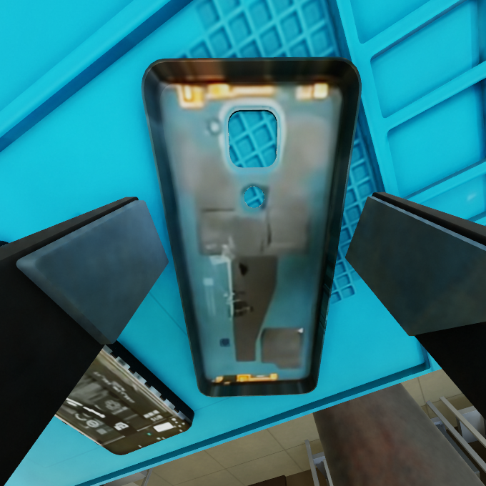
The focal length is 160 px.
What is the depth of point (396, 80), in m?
0.063
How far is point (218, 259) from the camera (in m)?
0.084
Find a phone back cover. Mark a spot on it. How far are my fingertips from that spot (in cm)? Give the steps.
Where the fingertips would meet: pixel (256, 231), depth ≈ 6.9 cm
Phone back cover: pixel (243, 315), depth ≈ 9.5 cm
Forward = object depth - fingertip depth = 9.5 - 6.9 = 2.6 cm
Right of the fingertips ≈ -0.8 cm
Down from the fingertips ≈ 4.4 cm
Straight-line distance = sqrt(forward^2 + right^2 + down^2) = sqrt(2.6^2 + (-0.8)^2 + 4.4^2) = 5.2 cm
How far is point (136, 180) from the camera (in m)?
0.072
